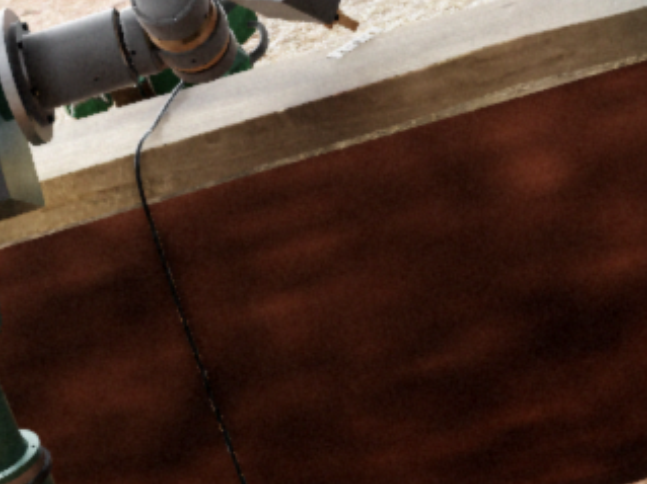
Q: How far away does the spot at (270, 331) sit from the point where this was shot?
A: approximately 4.38 metres
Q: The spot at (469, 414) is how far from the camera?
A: approximately 4.46 metres
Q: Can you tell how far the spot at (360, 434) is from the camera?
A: approximately 4.47 metres
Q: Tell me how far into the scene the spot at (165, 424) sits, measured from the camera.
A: approximately 4.45 metres
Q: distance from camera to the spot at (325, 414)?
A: approximately 4.43 metres
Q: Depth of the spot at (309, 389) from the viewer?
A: approximately 4.41 metres
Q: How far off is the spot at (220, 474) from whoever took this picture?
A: approximately 4.51 metres
